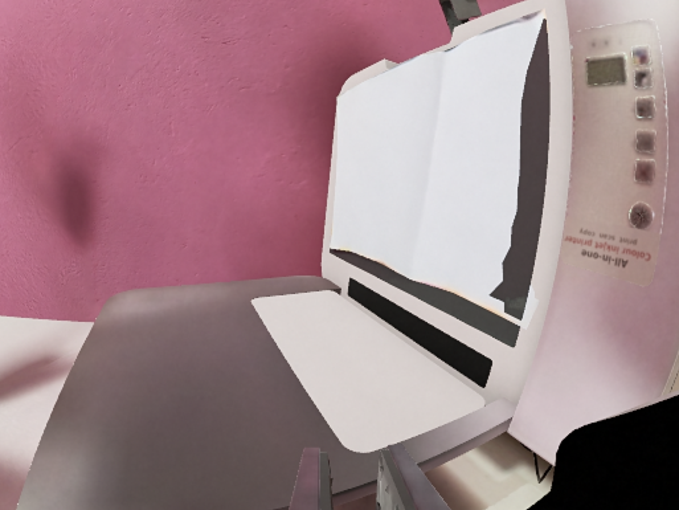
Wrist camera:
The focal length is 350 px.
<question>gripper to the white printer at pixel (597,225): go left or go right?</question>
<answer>Should be right.</answer>
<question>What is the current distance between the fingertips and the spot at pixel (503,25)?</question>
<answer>It measures 27.7 cm.</answer>
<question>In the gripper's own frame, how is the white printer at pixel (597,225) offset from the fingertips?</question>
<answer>The gripper should go 13.0 cm to the right, 8.1 cm up and 4.9 cm forward.</answer>
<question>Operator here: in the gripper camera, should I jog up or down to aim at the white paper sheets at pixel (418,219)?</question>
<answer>Needs to go up.</answer>
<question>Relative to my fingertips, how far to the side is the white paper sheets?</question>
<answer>From here, 7.7 cm to the right.</answer>
